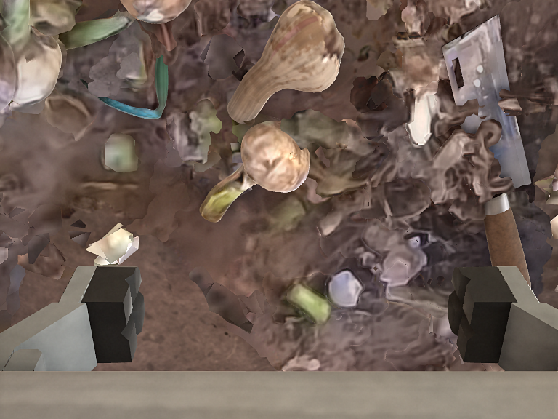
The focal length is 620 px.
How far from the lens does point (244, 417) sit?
97 millimetres

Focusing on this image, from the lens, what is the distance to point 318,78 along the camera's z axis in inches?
15.17

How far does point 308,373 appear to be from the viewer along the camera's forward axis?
4.21 inches

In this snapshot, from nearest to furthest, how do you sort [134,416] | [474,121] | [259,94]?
[134,416] < [259,94] < [474,121]

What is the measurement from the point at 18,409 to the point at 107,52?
36.6 centimetres

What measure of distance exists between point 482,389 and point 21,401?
2.93 inches

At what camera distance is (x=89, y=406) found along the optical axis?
0.099 m

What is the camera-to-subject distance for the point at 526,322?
0.446 feet

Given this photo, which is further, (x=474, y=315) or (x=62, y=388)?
(x=474, y=315)

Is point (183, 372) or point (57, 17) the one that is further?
point (57, 17)

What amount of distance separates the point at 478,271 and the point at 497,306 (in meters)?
0.012

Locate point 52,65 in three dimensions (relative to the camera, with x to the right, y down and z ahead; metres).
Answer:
(-0.135, -0.086, 0.372)

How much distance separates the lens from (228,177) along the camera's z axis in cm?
45.0

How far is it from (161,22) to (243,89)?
64 mm

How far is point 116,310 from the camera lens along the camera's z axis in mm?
140

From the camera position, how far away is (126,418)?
0.318ft

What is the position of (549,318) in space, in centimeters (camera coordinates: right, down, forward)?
(5.7, 2.3, 13.3)

